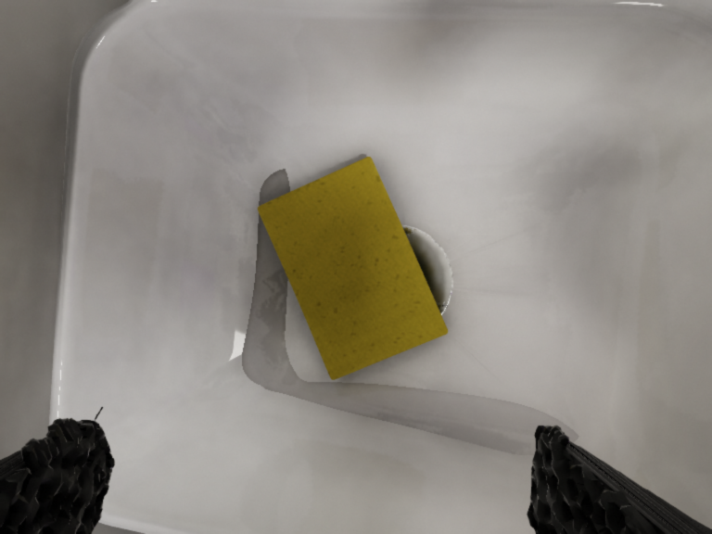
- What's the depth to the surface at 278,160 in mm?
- The surface at 278,160 appears at a camera distance of 306 mm.
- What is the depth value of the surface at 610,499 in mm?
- The depth of the surface at 610,499 is 69 mm.
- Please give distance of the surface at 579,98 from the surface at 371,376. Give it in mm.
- From the surface at 579,98 to the surface at 371,376 it is 192 mm.
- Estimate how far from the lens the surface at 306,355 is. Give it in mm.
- The range from the camera to the surface at 306,355 is 306 mm.
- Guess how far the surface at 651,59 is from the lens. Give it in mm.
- The depth at the surface at 651,59 is 213 mm.
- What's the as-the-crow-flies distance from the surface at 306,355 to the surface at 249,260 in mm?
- Measured in 3D, the distance from the surface at 306,355 to the surface at 249,260 is 69 mm.
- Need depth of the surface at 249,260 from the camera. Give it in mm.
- Judging by eye, the surface at 249,260 is 307 mm from the camera.
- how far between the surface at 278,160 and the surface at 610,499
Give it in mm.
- The surface at 278,160 and the surface at 610,499 are 271 mm apart.
